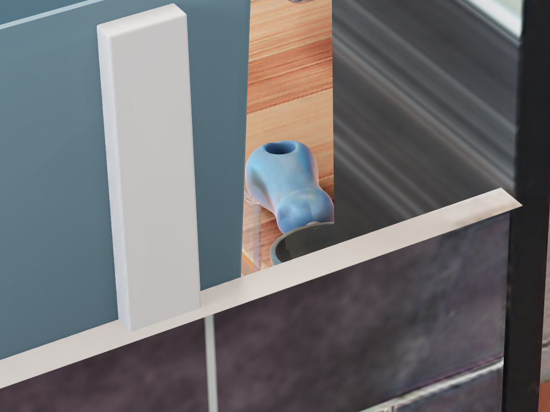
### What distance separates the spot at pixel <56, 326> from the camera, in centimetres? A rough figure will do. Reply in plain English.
About 50 cm from the camera.

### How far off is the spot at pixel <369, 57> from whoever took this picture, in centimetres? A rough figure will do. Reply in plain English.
Roughly 59 cm from the viewpoint.

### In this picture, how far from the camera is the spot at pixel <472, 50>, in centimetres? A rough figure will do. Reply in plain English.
It's 54 cm away.

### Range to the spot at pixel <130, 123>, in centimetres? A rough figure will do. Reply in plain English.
Roughly 47 cm from the viewpoint.

